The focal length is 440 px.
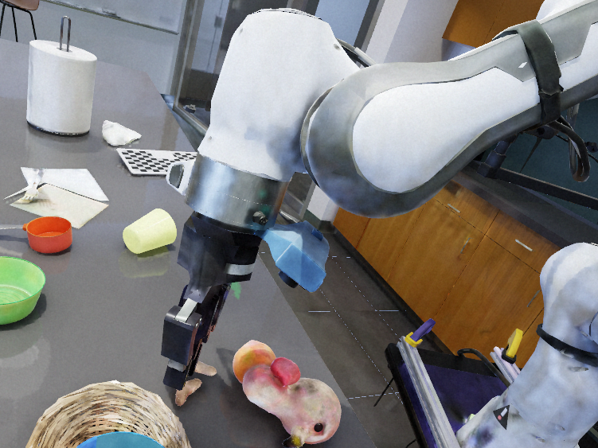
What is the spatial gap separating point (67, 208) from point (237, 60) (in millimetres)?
713

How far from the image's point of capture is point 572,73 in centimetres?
31.1

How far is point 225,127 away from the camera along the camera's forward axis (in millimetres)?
362

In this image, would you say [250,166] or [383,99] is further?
[250,166]

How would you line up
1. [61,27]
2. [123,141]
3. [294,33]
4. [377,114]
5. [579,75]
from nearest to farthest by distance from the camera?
[377,114]
[579,75]
[294,33]
[61,27]
[123,141]

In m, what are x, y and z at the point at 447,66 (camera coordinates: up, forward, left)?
(0.099, 0.293, -0.092)

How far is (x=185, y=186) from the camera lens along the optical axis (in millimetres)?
396

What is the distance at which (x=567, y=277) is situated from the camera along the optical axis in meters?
0.645

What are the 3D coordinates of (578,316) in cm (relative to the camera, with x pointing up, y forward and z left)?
(-12.6, 62.3, -37.5)

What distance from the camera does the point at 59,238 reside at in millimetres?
747

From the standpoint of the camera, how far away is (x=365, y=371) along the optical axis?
2206 mm

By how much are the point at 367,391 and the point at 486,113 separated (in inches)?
78.33

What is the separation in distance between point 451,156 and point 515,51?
0.077 m

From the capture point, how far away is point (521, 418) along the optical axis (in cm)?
66.8

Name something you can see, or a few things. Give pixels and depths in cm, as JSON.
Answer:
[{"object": "paper towel roll", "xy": [48, 95], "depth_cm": 117.0}, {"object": "white paper", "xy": [92, 190], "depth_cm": 100.2}, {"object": "orange pink plush toy", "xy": [273, 391], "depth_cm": 57.3}, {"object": "small green bowl", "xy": [4, 291], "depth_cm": 63.9}]

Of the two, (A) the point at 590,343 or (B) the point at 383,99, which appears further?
(A) the point at 590,343

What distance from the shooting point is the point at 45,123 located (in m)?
1.200

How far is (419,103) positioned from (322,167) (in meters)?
0.071
